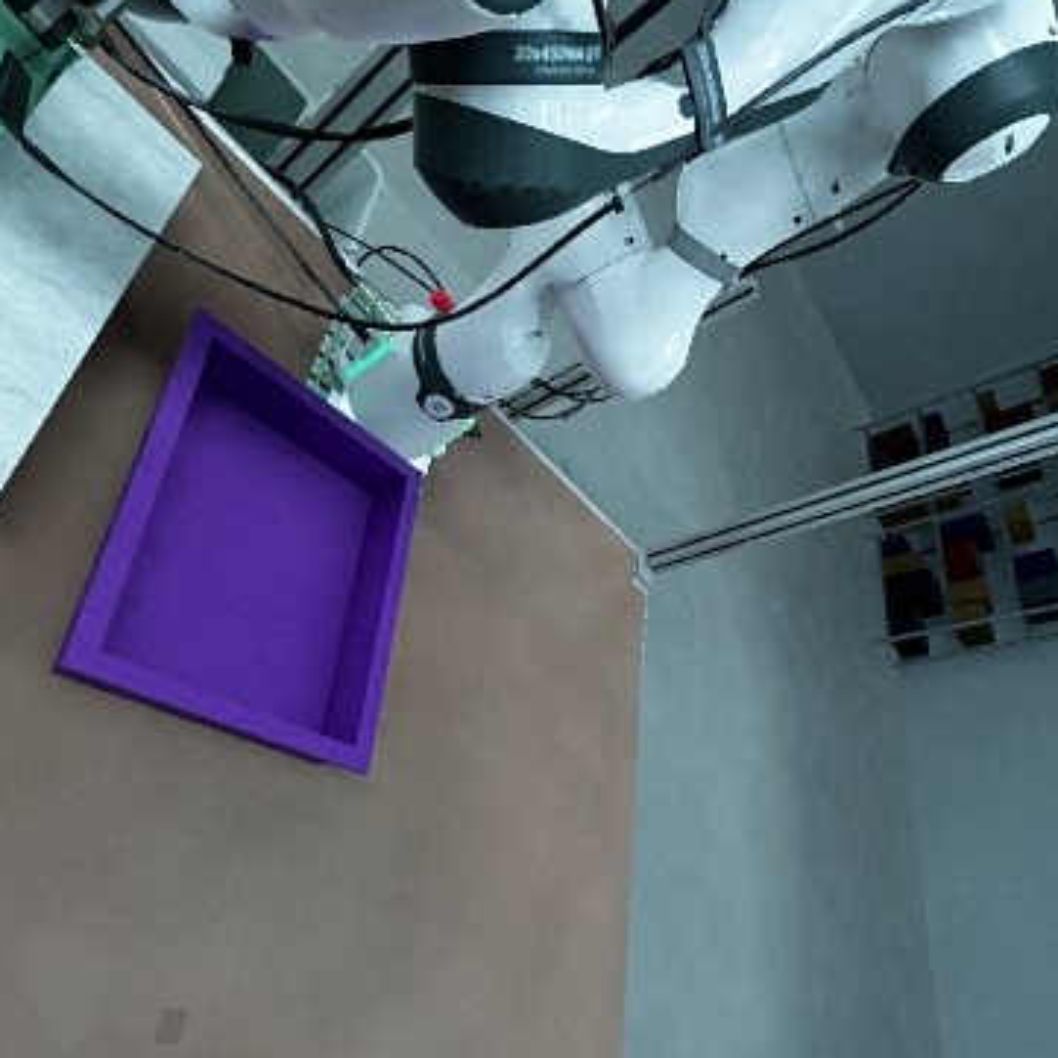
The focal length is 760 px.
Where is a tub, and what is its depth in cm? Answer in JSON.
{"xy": [279, 526], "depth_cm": 83.7}
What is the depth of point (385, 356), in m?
0.89
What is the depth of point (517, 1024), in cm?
95.5
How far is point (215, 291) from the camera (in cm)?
84.4
